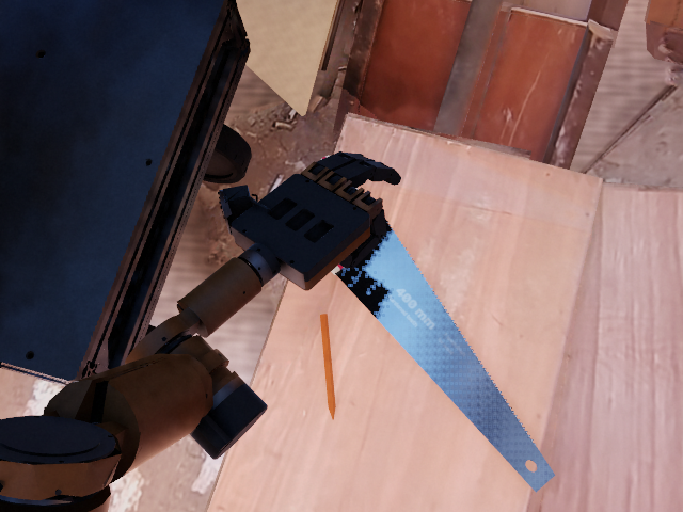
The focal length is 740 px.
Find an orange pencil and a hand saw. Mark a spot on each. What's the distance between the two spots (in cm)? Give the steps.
Orange pencil: at (326, 353), depth ≈ 103.3 cm
Hand saw: at (394, 269), depth ≈ 106.4 cm
Gap in the image plane ≈ 15.3 cm
Depth gap = 106.4 - 103.3 = 3.1 cm
Distance = sqrt(gap in the image plane^2 + depth gap^2) = sqrt(15.3^2 + 3.1^2) = 15.6 cm
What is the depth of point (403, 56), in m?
1.209
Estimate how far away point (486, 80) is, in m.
1.202
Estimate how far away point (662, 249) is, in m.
1.056
